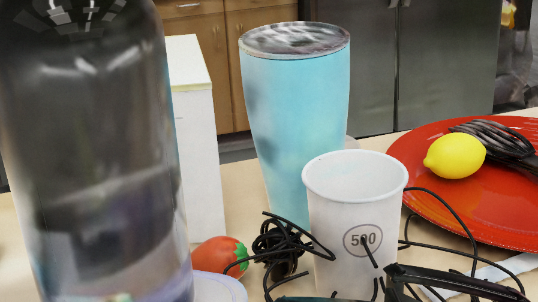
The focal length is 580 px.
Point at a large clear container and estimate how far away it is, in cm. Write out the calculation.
Pixel: (117, 135)
Opposite edges: (1, 157), (176, 136)
Size in pixels = √((176 − 1)² + (157 − 136)²) = 176 px
Actual size ≈ 8.7 cm
Depth = focal length × actual size / size in pixels = 580 × 8.7 / 176 = 28.7 cm
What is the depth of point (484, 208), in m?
0.542
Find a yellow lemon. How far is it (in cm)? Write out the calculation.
Pixel: (461, 150)
Opposite edges: (431, 144), (479, 167)
Size in pixels = √((479 − 431)² + (167 − 144)²) = 53 px
Actual size ≈ 5.1 cm
Depth = focal length × actual size / size in pixels = 580 × 5.1 / 53 = 55.8 cm
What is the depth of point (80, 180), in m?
0.278
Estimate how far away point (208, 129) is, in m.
0.490
